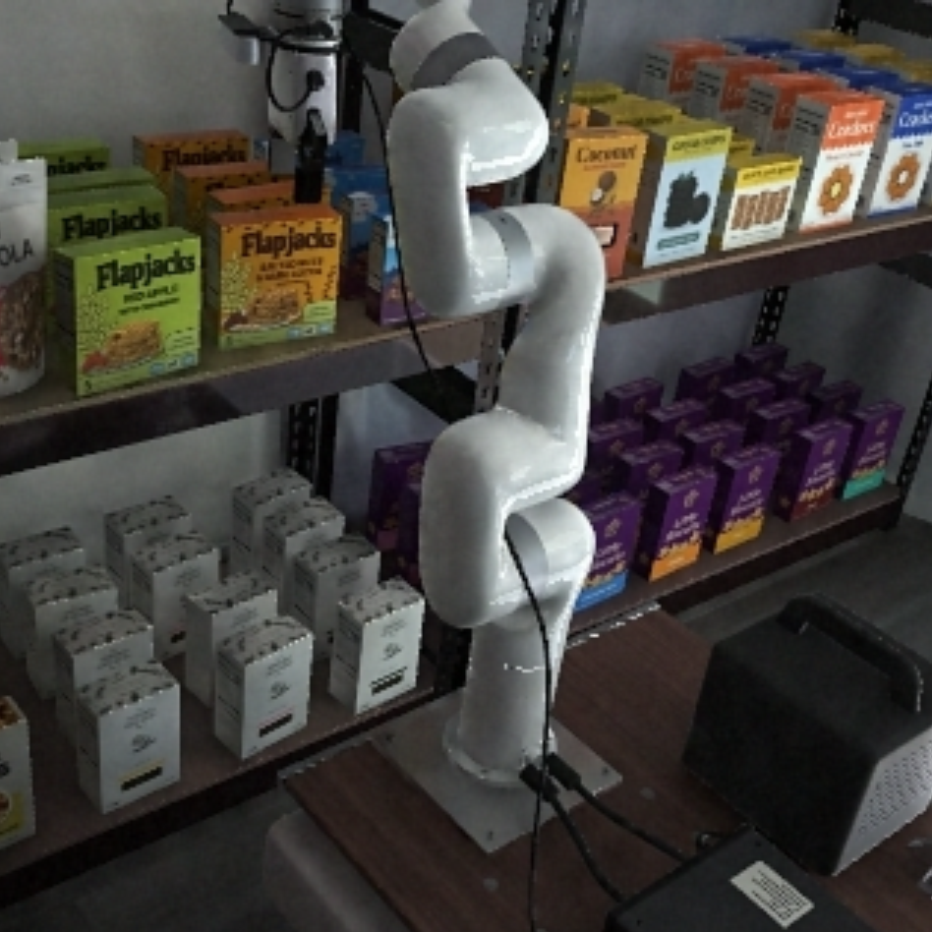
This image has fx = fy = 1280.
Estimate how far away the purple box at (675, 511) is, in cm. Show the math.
Physical size ≈ 20.9 cm
Edges: (659, 578), (686, 469)
Size in pixels = √((686 - 659)² + (578 - 469)²) = 112 px
Depth = focal length · physical size / size in pixels = 1280 · 20.9 / 112 = 238.9 cm
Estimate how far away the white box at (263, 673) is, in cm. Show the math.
Physical size ≈ 19.2 cm
Edges: (263, 619), (263, 748)
Size in pixels = 748 - 619 = 129 px
Depth = focal length · physical size / size in pixels = 1280 · 19.2 / 129 = 190.5 cm
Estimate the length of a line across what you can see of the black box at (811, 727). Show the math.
Physical size ≈ 29.3 cm
Edges: (708, 660), (928, 802)
Size in pixels = √((928 - 708)² + (802 - 660)²) = 262 px
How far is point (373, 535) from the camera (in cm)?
230.2
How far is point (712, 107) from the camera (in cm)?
215.4
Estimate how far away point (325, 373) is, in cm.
155.9
